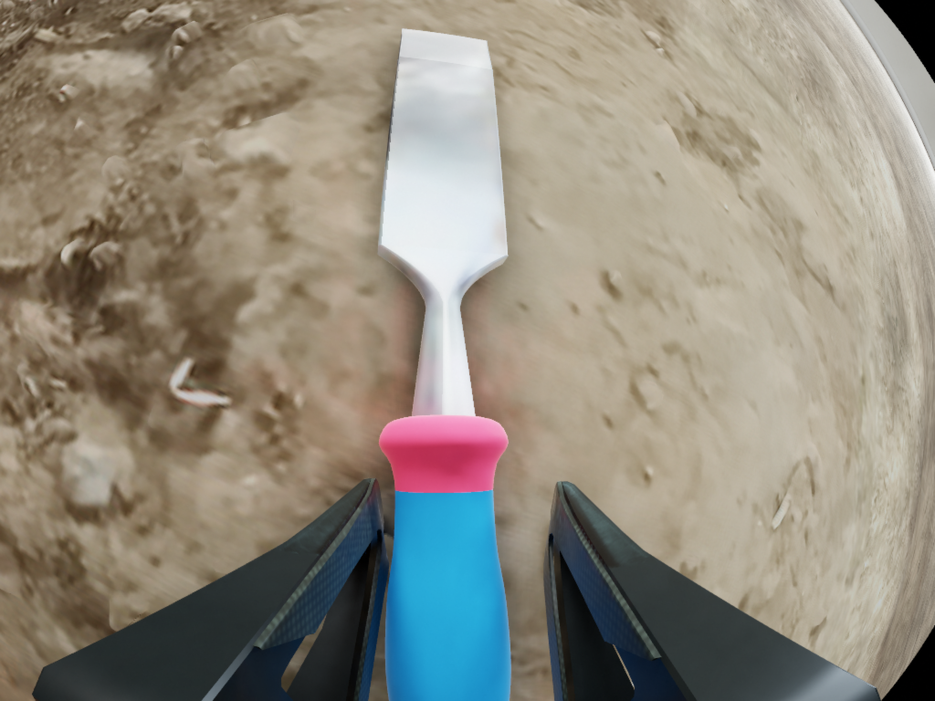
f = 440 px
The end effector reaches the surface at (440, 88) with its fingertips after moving 1 cm left, 10 cm up and 8 cm forward.
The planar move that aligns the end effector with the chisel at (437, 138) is 1 cm left and 8 cm up.
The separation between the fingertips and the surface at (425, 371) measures 3 cm.
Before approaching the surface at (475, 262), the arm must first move 0 cm right and 5 cm up.
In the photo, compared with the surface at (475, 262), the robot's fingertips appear lower.
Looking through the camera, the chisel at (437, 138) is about 12 cm away.
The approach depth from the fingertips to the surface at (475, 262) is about 4 cm.
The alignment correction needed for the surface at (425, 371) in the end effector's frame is 1 cm left and 3 cm up.
